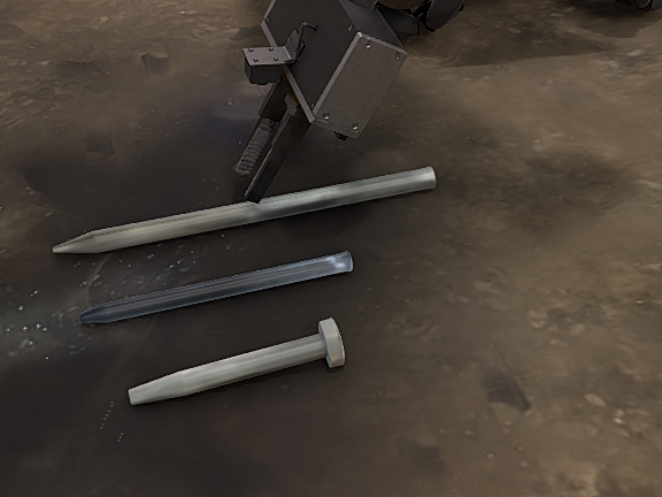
Say which is more distant from the camera: the spot at pixel (175, 48) or the blue-grey metal rod at (191, 296).
1: the blue-grey metal rod at (191, 296) 2: the spot at pixel (175, 48)
Answer: 2
Along the viewing direction, how far away is the grey steel punch at (398, 183)?
1: 64.0 inches 2: 38.1 inches
Answer: 2
Tell me the distance from the viewpoint to the spot at pixel (476, 68).
1: 20.5 inches 2: 9.4 inches 3: 45.0 inches 4: 98.5 inches
Answer: 3
How far into the scene is the off-white hex bolt at (220, 375), counting from the camera?
1: 120.7 inches 2: 31.4 inches 3: 61.6 inches
Answer: 2
The grey steel punch at (398, 183) and the blue-grey metal rod at (191, 296): distance?
1: 8.4 inches 2: 32.3 inches 3: 16.5 inches
Answer: 1
